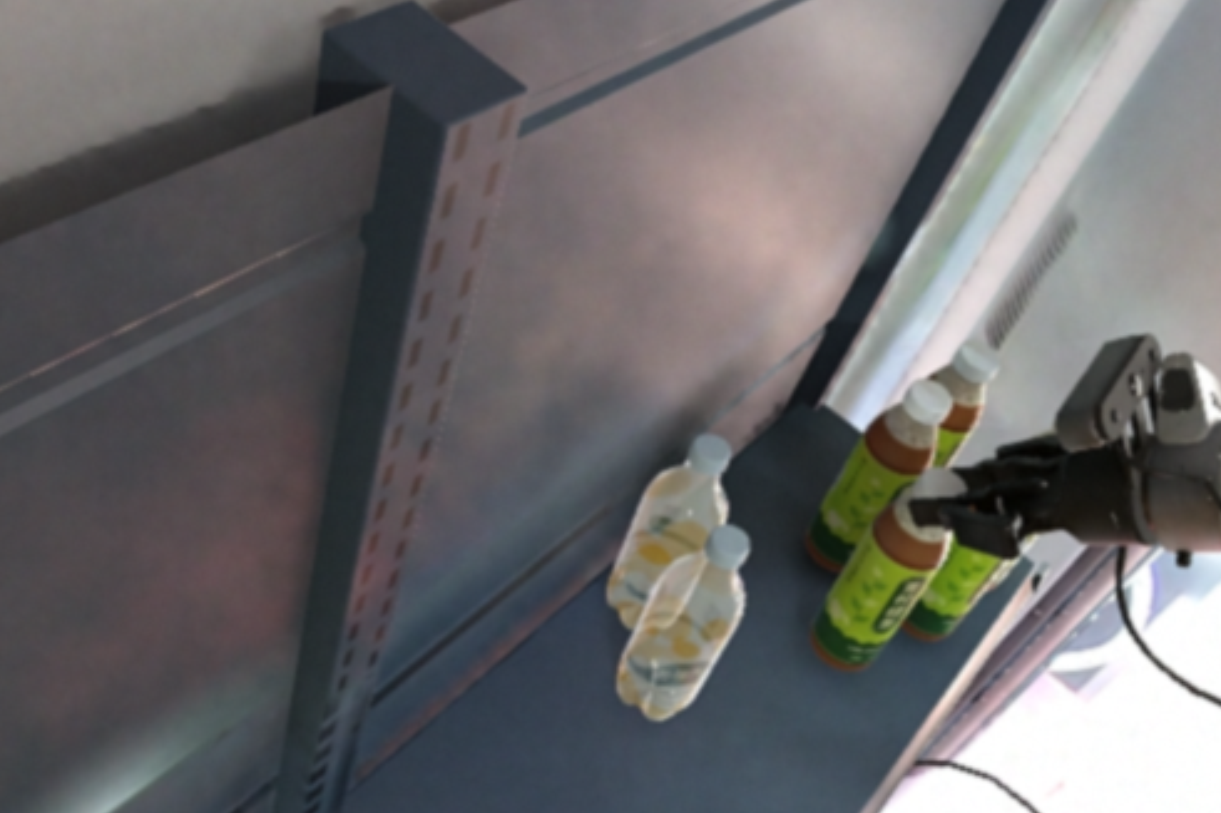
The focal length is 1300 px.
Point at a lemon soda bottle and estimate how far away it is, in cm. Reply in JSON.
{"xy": [675, 660], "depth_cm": 96.6}
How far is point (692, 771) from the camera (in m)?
1.03
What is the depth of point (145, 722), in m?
0.57
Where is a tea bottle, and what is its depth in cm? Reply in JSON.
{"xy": [876, 592], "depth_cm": 103.2}
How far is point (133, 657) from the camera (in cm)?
52.5
